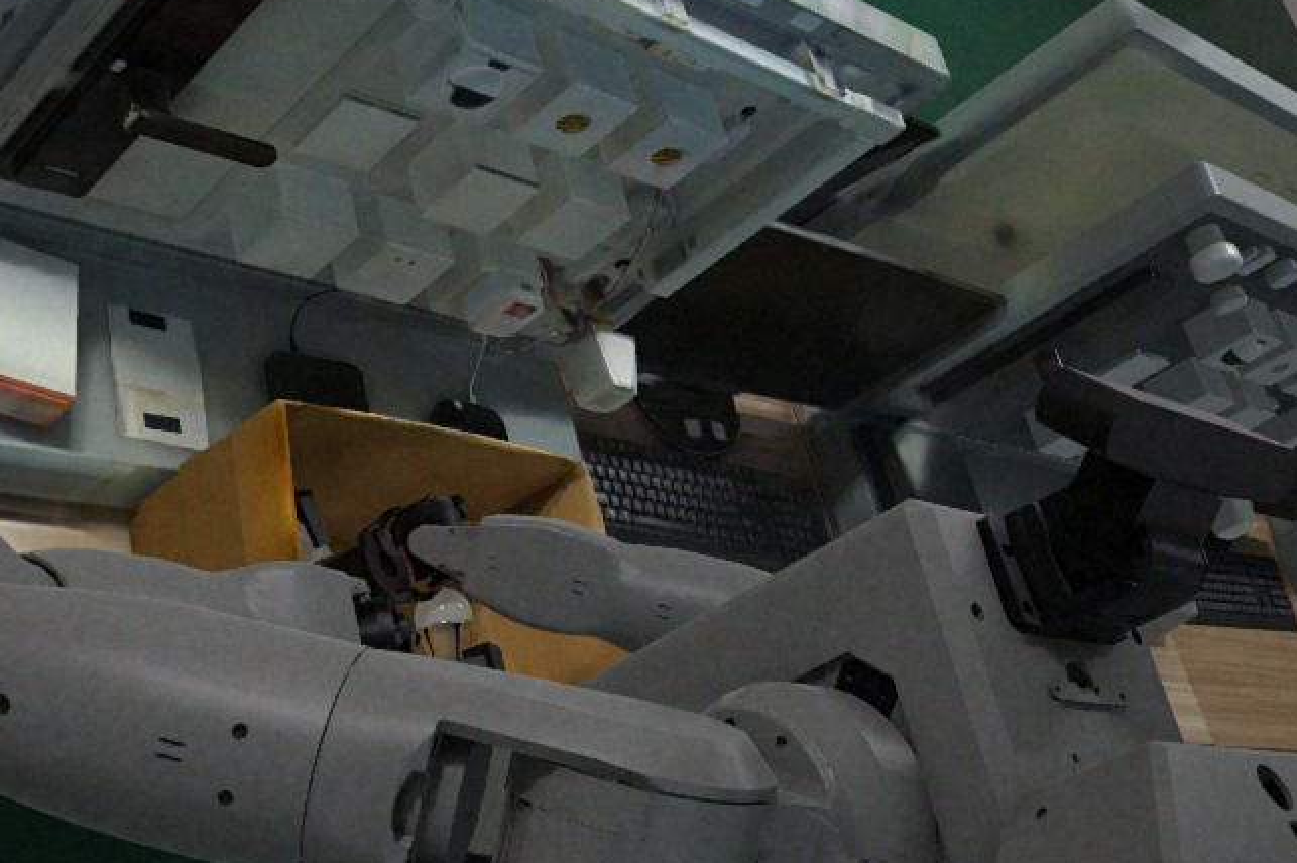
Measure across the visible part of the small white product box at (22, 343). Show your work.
Physical size ≈ 15.8 cm
Opposite edges: (18, 420), (28, 248)
Size in pixels = √((28 - 18)² + (420 - 248)²) = 172 px
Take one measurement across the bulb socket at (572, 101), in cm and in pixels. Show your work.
Physical size ≈ 10.4 cm
Opposite edges: (546, 149), (603, 48)
Size in pixels = √((603 - 546)² + (149 - 48)²) = 116 px
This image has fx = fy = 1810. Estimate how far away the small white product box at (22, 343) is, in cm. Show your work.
Distance = focal length × physical size / size in pixels = 1810 × 15.8 / 172 = 166.3 cm
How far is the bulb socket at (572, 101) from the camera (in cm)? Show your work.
Distance = focal length × physical size / size in pixels = 1810 × 10.4 / 116 = 162.3 cm
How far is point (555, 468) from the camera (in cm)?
181.2
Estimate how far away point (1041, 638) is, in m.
0.91
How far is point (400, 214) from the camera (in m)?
1.79
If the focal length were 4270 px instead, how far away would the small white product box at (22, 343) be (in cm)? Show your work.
Distance = focal length × physical size / size in pixels = 4270 × 15.8 / 172 = 392.2 cm
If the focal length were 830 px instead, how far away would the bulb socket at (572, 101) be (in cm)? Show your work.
Distance = focal length × physical size / size in pixels = 830 × 10.4 / 116 = 74.4 cm
